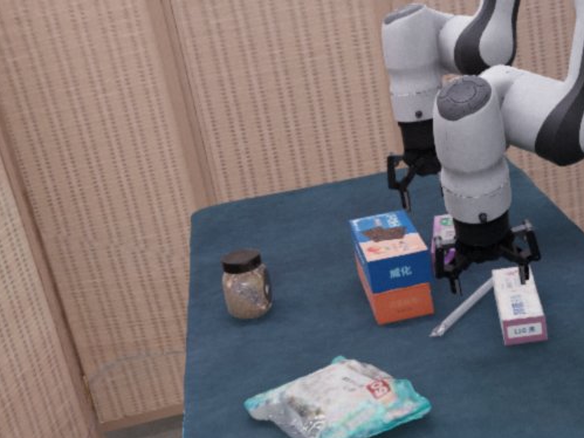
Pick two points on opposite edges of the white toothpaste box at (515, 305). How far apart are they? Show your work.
Actual span ≈ 6.3 cm
Opposite edges: (497, 309), (539, 300)
Apparent span = √((539 − 497)² + (309 − 300)²) = 43 px
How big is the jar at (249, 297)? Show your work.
Actual span ≈ 7.6 cm
Opposite edges: (243, 273), (254, 317)
Apparent span = √((254 − 243)² + (317 − 273)²) = 45 px
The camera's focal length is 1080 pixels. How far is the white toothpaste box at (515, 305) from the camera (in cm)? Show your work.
Distance = focal length × actual span ÷ apparent span = 1080 × 6.3 ÷ 43 = 158.2 cm
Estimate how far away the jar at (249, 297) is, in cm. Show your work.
Distance = focal length × actual span ÷ apparent span = 1080 × 7.6 ÷ 45 = 182.4 cm
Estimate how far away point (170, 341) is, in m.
2.973
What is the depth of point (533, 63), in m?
2.765
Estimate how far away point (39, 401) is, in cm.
221.9
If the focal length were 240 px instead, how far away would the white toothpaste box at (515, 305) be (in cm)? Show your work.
Distance = focal length × actual span ÷ apparent span = 240 × 6.3 ÷ 43 = 35.2 cm
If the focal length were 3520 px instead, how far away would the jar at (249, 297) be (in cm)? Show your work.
Distance = focal length × actual span ÷ apparent span = 3520 × 7.6 ÷ 45 = 594.5 cm
